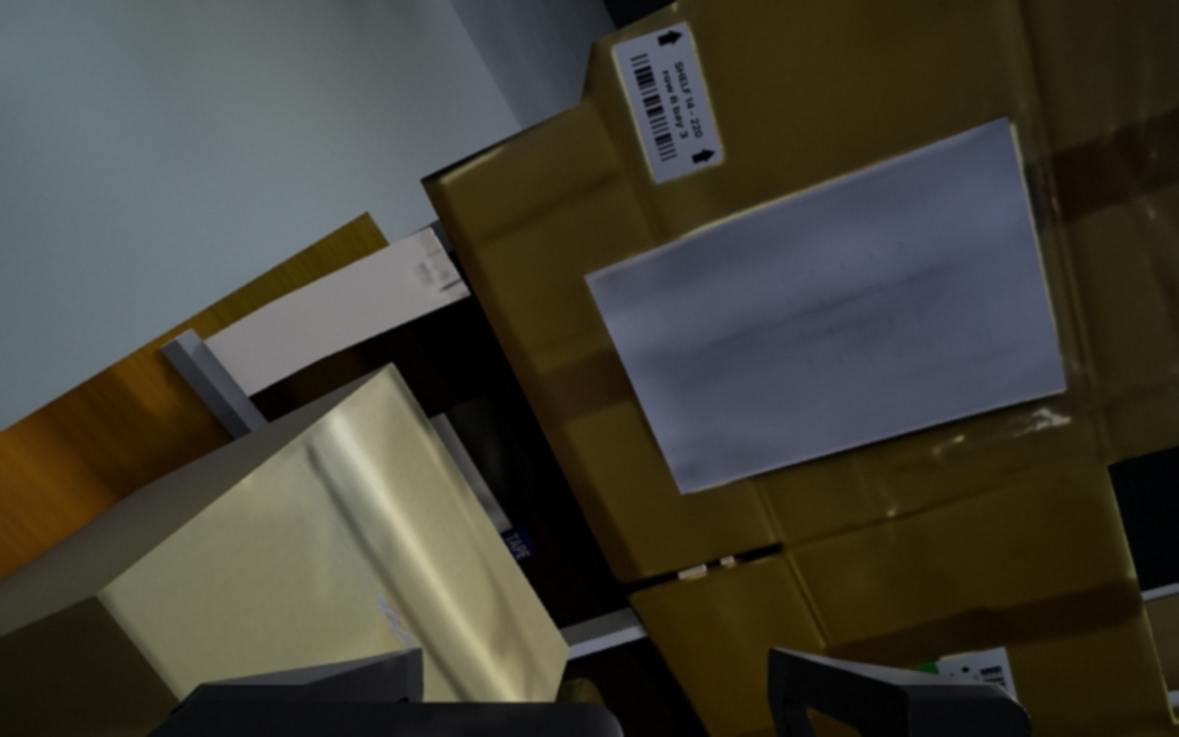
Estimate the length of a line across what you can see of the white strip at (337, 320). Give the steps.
Physical size ≈ 6.2 cm
Endpoints: (319, 279), (349, 346)
Size in pixels = √((349 - 319)² + (346 - 279)²) = 73 px
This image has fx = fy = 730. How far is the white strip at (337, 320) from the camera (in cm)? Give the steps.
Distance = focal length · physical size / size in pixels = 730 · 6.2 / 73 = 62.0 cm
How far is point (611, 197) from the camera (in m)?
0.515
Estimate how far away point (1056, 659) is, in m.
0.645
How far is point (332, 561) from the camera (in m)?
0.374
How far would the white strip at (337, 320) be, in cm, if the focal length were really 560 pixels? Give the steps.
Distance = focal length · physical size / size in pixels = 560 · 6.2 / 73 = 47.6 cm
